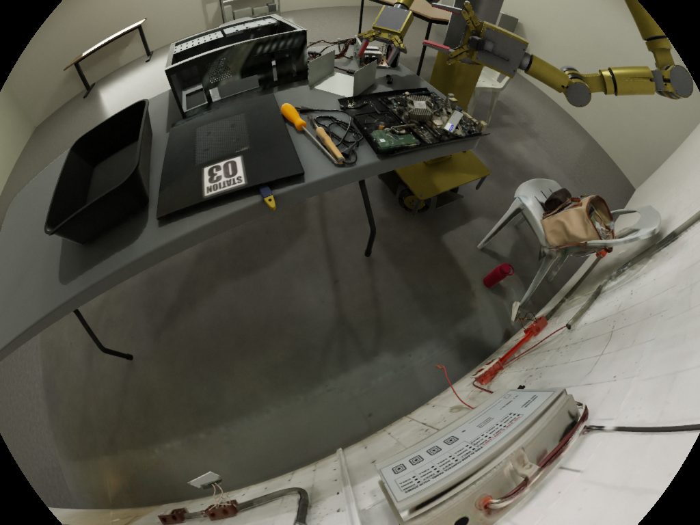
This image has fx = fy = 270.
In this picture, how far from the camera is the black computer side panel at (218,141) in metres? Roughly is fine. -> 0.54 m
I'd like the distance from the camera to the black computer case at (202,89). (Unit: metres) Roughly is fine. -> 0.68 m
Estimate the depth separation of the surface at (452,312) relative to the plastic chair at (648,225). (Unit: metres) Roughly is fine. -> 0.62 m
Ranking the surface at (83,166) and the beige handbag at (582,217) by distance from the camera, which comes out farther? -> The beige handbag at (582,217)
Could you figure out which of the surface at (342,286) and the black plastic tub at (111,149) is farther away? -> The surface at (342,286)
